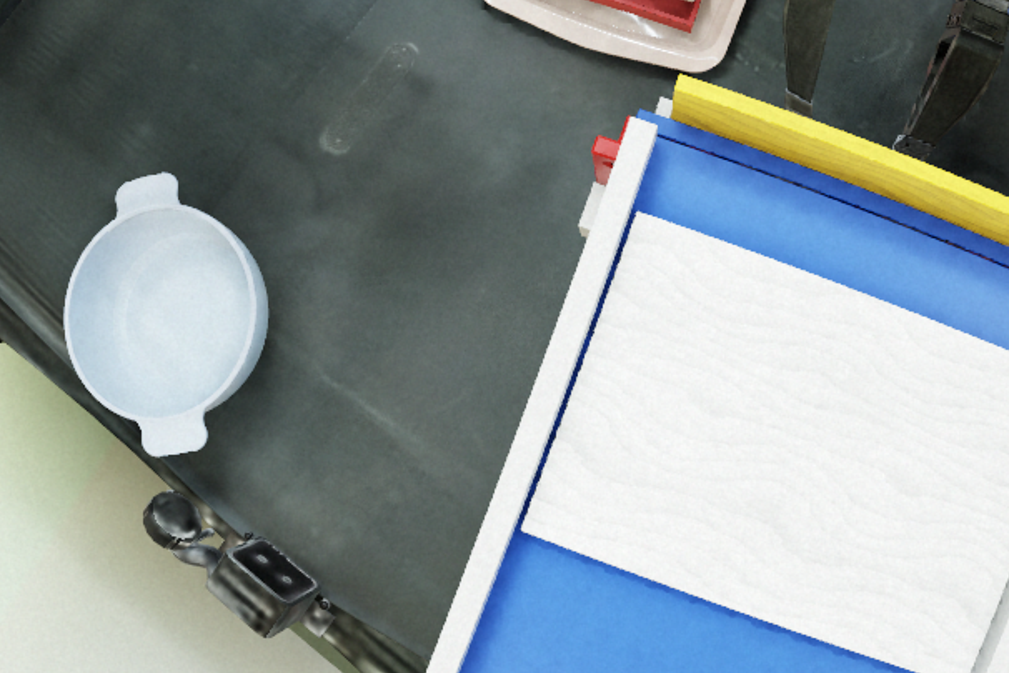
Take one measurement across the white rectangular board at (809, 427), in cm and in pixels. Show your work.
Real size ≈ 10.0 cm
Opposite edges: (742, 612), (860, 291)
Apparent size = √((860 − 742)² + (612 − 291)²) = 342 px
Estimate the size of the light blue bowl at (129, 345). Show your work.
Real size ≈ 12.2 cm
Opposite edges: (104, 405), (221, 224)
Apparent size = √((221 − 104)² + (405 − 224)²) = 216 px
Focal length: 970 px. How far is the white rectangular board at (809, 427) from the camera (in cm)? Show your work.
Distance from the camera = focal length × real size ÷ apparent size = 970 × 10.0 ÷ 342 = 28.4 cm
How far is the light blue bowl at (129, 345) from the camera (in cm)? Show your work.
Distance from the camera = focal length × real size ÷ apparent size = 970 × 12.2 ÷ 216 = 54.8 cm
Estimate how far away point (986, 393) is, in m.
0.260
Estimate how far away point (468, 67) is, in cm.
54.1
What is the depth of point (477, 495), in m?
0.526
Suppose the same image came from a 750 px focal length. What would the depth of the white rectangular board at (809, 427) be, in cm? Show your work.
Distance from the camera = focal length × real size ÷ apparent size = 750 × 10.0 ÷ 342 = 21.9 cm
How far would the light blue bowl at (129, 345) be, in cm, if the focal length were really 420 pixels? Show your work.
Distance from the camera = focal length × real size ÷ apparent size = 420 × 12.2 ÷ 216 = 23.7 cm
